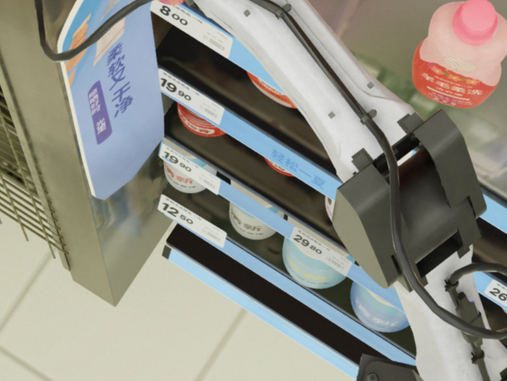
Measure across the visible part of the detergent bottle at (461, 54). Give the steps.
Real size ≈ 7.2 cm
Endpoints: (420, 42), (500, 67)
Size in the image = √((500 − 420)² + (67 − 42)²) = 84 px
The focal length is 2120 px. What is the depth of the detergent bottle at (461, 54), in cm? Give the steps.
Depth = focal length × real size / size in the image = 2120 × 7.2 / 84 = 181.7 cm
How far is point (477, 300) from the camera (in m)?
1.578
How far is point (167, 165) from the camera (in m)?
2.699
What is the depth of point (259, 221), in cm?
266.1
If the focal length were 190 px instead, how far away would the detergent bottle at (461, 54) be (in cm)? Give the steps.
Depth = focal length × real size / size in the image = 190 × 7.2 / 84 = 16.3 cm
